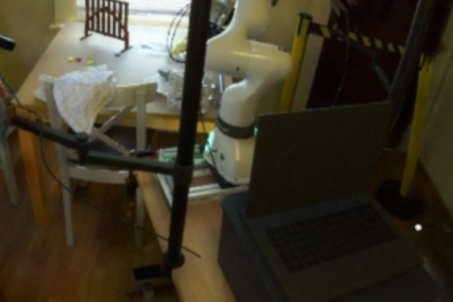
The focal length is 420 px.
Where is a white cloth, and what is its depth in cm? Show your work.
Location: (97, 89)
Edges: (56, 106), (111, 101)
Size in the image = √((111 − 56)² + (106 − 101)²) = 55 px
Actual size ≈ 19.5 cm
Distance from the camera = focal length × actual size ÷ size in the image = 420 × 19.5 ÷ 55 = 148.9 cm
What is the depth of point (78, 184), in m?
2.33
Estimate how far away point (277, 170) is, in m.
0.83
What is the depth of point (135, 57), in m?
1.99
